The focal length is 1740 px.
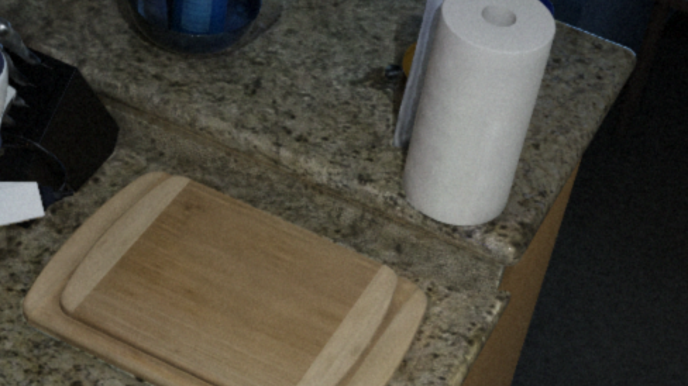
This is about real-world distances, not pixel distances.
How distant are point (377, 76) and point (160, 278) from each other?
0.446m

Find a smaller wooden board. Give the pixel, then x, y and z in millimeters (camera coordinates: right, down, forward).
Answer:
(309, 296), at (-43, 130, 2176)

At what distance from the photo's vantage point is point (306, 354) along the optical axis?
2.103m

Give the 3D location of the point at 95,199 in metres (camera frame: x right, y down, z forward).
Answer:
(-0.327, 0.008, 2.300)

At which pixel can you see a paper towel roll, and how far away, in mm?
(477, 96), 2051 mm

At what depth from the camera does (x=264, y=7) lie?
2.474m

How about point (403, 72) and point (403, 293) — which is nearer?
point (403, 293)

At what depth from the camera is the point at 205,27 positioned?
7.688 feet

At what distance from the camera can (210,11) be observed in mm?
2329

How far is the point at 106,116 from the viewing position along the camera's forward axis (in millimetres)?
2293

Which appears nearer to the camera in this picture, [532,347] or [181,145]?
[181,145]

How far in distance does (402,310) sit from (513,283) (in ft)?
1.240

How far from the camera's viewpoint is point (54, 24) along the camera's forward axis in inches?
93.58

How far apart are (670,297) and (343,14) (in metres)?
1.350

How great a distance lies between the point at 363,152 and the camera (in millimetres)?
2272

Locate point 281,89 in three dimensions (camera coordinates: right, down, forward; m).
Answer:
(-0.084, -0.139, 2.344)

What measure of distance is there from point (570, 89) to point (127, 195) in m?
0.636

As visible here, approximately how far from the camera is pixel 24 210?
72.31 inches

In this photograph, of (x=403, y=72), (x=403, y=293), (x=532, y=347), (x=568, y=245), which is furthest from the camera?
(x=568, y=245)
